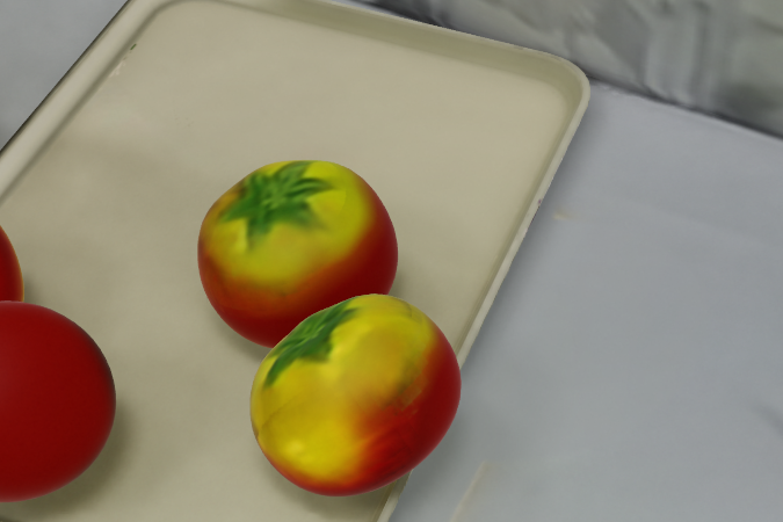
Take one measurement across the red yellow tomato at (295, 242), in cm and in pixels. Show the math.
True size ≈ 7.2 cm
Opposite edges: (203, 286), (382, 203)
Size in the image = √((382 − 203)² + (286 − 203)²) = 197 px
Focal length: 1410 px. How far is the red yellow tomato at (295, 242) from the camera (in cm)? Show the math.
Distance from the camera = focal length × true size ÷ size in the image = 1410 × 7.2 ÷ 197 = 51.5 cm
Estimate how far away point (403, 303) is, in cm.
48.0
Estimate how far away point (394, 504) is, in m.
0.487
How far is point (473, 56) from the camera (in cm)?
64.4
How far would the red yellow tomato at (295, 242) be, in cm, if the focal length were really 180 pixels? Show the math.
Distance from the camera = focal length × true size ÷ size in the image = 180 × 7.2 ÷ 197 = 6.6 cm
